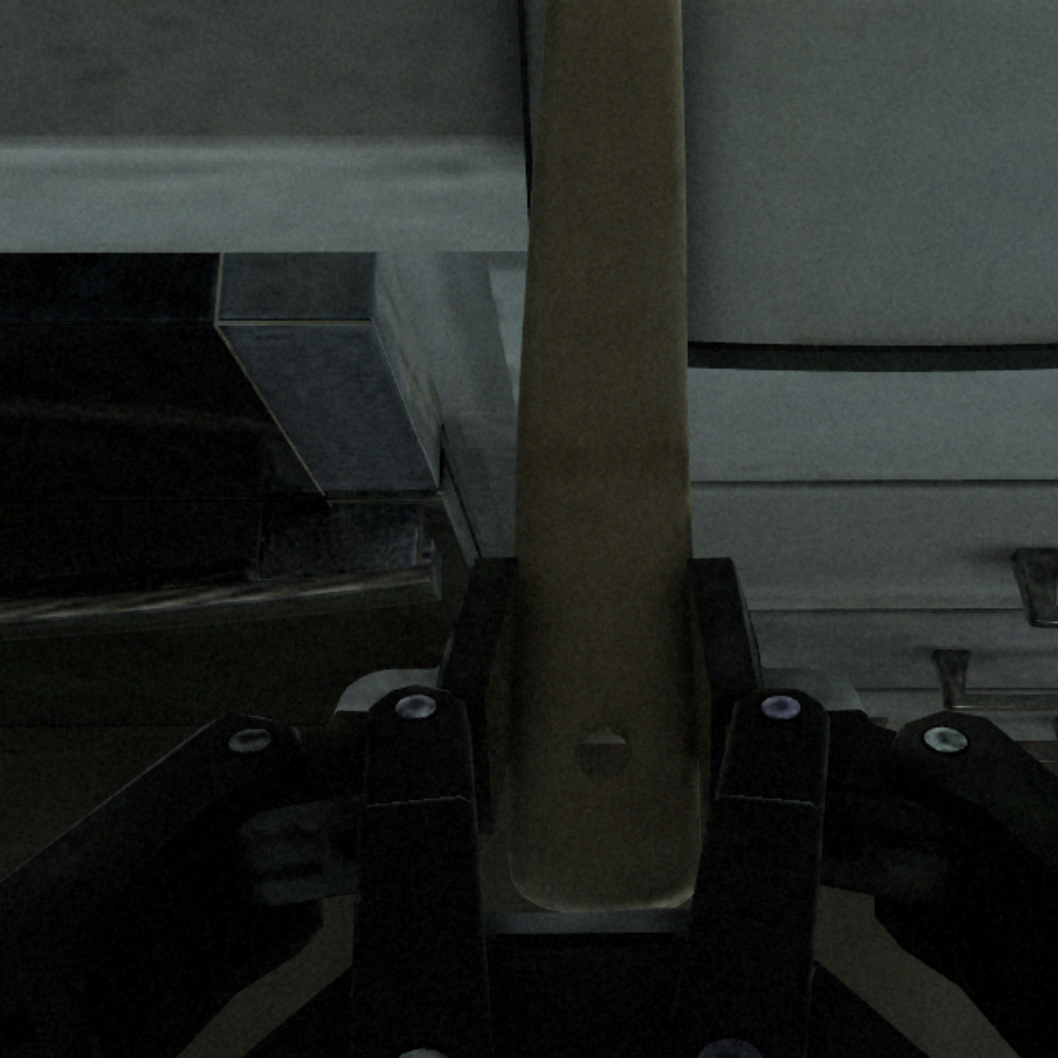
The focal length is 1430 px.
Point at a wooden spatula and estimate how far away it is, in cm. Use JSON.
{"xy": [600, 106], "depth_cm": 23.6}
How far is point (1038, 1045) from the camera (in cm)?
15.1
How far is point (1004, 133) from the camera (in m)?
0.257
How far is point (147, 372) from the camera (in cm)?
37.9
